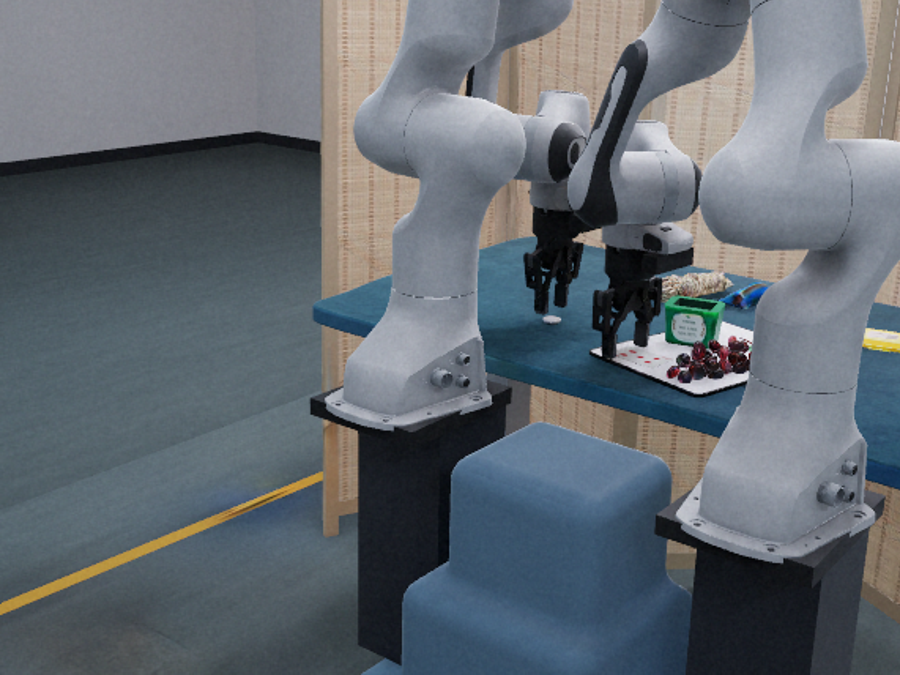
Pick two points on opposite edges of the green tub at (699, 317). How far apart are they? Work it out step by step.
Actual size ≈ 8.6 cm
Edge pixels: (665, 318), (721, 326)
Apparent size = √((721 - 665)² + (326 - 318)²) = 57 px
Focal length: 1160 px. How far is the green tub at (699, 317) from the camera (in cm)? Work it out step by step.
Depth = focal length · actual size / apparent size = 1160 · 8.6 / 57 = 175.0 cm
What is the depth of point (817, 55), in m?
1.13
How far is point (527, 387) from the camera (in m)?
2.18
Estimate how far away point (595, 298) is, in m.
1.66
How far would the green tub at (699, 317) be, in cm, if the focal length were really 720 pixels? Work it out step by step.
Depth = focal length · actual size / apparent size = 720 · 8.6 / 57 = 108.6 cm
